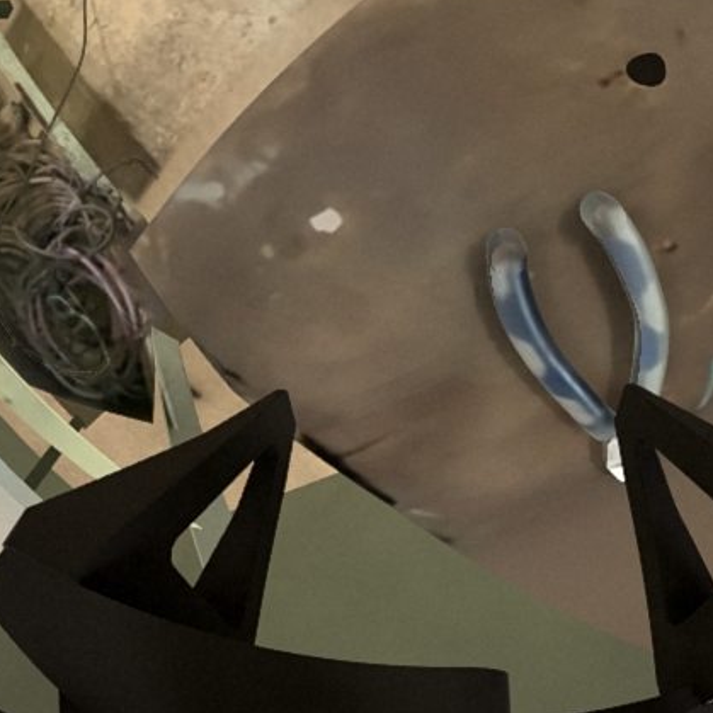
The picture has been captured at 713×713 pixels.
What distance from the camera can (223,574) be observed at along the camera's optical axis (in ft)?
0.314

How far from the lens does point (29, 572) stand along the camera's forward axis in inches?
1.79

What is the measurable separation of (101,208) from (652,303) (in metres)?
0.883

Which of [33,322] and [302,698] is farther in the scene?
[33,322]

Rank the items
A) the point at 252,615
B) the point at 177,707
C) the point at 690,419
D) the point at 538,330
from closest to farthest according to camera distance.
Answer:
the point at 177,707 < the point at 690,419 < the point at 252,615 < the point at 538,330

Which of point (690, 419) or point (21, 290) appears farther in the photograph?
point (21, 290)

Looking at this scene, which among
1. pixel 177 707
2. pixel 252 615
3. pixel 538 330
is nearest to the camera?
pixel 177 707

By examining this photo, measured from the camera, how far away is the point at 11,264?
0.738m

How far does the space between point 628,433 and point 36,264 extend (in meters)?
0.974

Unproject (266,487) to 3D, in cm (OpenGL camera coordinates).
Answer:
(-2.3, -3.3, -10.7)

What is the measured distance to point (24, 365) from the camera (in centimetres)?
88.7

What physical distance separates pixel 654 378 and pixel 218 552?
163 mm

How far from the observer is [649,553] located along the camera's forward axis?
0.266 ft

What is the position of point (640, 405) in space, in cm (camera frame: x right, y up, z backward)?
(6.6, -1.4, -8.9)

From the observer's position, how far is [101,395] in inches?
35.19

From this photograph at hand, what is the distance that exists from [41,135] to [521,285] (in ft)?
3.429

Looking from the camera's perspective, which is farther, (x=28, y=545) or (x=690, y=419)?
(x=690, y=419)

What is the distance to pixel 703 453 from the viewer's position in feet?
0.205

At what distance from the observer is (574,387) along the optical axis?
0.522 feet

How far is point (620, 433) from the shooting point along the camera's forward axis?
0.334 ft

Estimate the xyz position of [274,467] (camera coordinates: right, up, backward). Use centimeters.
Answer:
(-2.1, -2.8, -11.0)

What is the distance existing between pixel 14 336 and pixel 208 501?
106.0cm

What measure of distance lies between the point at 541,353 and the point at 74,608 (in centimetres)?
15.4
